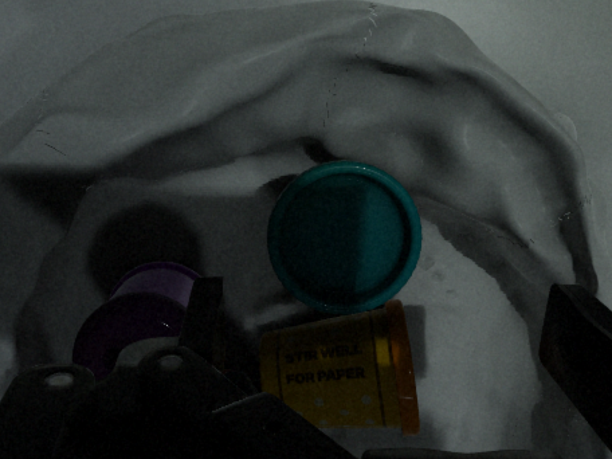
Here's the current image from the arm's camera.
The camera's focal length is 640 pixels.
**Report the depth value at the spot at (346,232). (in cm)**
Maybe 21.7 cm.

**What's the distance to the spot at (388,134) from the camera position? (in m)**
Its depth is about 0.236 m.

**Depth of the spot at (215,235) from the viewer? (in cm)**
That's 26.1 cm.

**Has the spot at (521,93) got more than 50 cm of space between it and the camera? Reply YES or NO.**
NO.

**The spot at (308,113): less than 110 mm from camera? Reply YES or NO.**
NO.

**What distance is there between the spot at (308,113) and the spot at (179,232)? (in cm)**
Around 8.0 cm.

